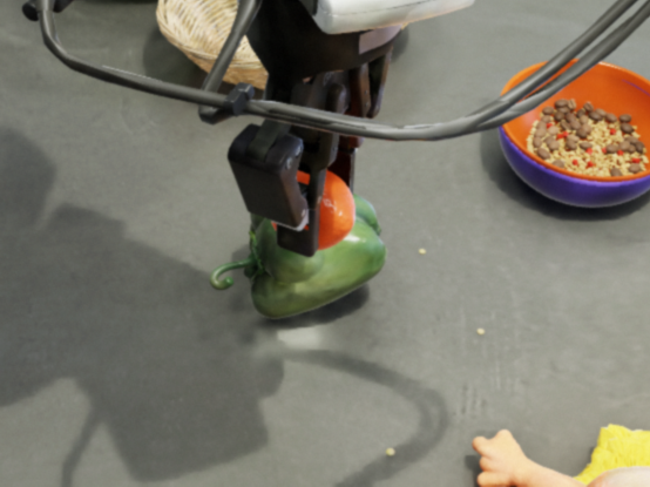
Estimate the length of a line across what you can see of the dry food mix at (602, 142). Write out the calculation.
Physical span ≈ 8.8 cm
Opposite edges: (532, 124), (644, 154)
Apparent span = √((644 - 532)² + (154 - 124)²) = 116 px
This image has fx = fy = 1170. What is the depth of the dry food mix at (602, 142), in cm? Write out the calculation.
Distance from the camera = focal length · physical span / apparent span = 1170 · 8.8 / 116 = 88.8 cm
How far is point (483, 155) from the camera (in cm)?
89.6
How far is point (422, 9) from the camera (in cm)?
43.9
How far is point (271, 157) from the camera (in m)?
0.511
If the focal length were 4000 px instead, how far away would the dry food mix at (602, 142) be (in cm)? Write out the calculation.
Distance from the camera = focal length · physical span / apparent span = 4000 · 8.8 / 116 = 303.4 cm
